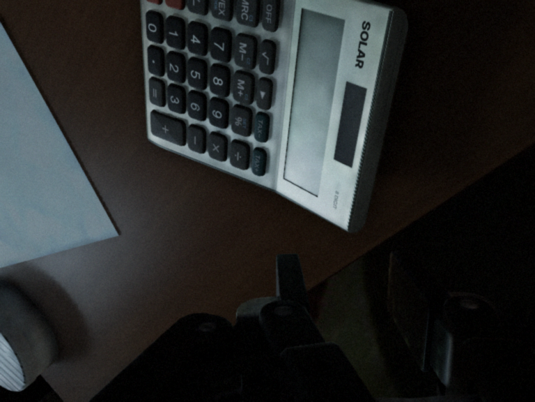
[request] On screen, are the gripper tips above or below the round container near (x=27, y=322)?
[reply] above
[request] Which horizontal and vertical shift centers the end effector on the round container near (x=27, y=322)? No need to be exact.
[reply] 24cm to the left, 17cm down
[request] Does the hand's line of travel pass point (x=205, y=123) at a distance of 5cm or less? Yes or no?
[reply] no
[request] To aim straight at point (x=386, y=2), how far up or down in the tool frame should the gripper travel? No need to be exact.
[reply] 9cm up
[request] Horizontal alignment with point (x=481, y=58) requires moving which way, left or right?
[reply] right
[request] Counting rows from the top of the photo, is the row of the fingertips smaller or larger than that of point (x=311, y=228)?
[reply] larger
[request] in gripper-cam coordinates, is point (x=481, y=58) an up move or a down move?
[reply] up
